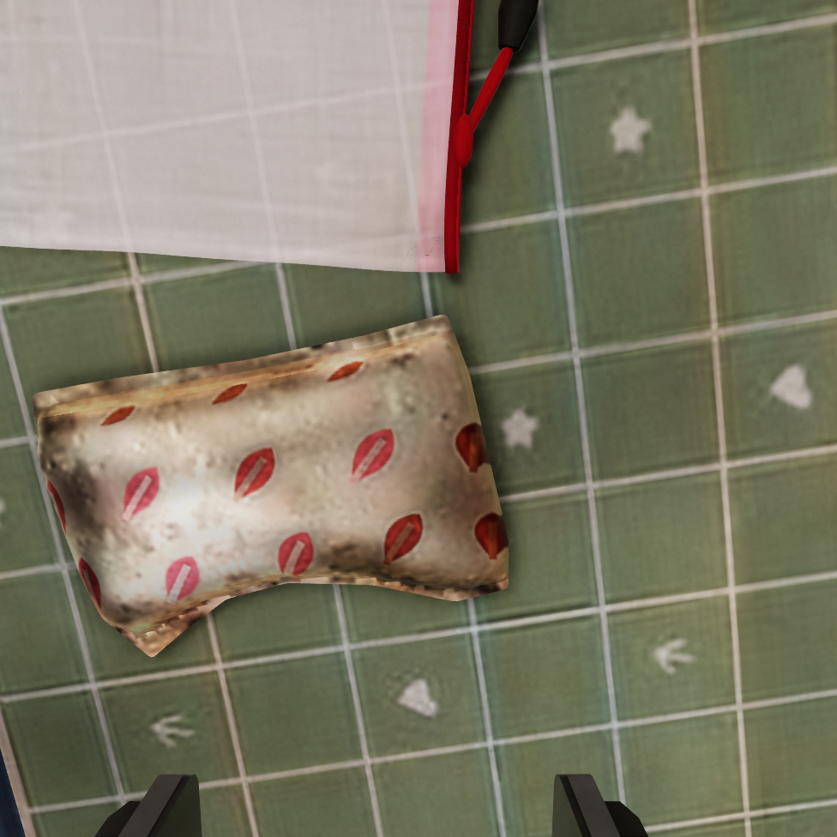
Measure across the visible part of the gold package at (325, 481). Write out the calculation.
Real span ≈ 15.0 cm
Endpoints: (63, 532), (486, 450)
Span in pixels = √((486 - 63)² + (532 - 450)²) = 431 px
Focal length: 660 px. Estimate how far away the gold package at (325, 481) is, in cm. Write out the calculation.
Distance = focal length · real span / span in pixels = 660 · 15.0 / 431 = 23.0 cm
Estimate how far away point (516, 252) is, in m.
0.235
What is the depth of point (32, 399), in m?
0.241
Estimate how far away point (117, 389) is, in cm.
23.0
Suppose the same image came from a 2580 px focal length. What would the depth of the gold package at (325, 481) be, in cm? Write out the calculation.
Distance = focal length · real span / span in pixels = 2580 · 15.0 / 431 = 89.8 cm
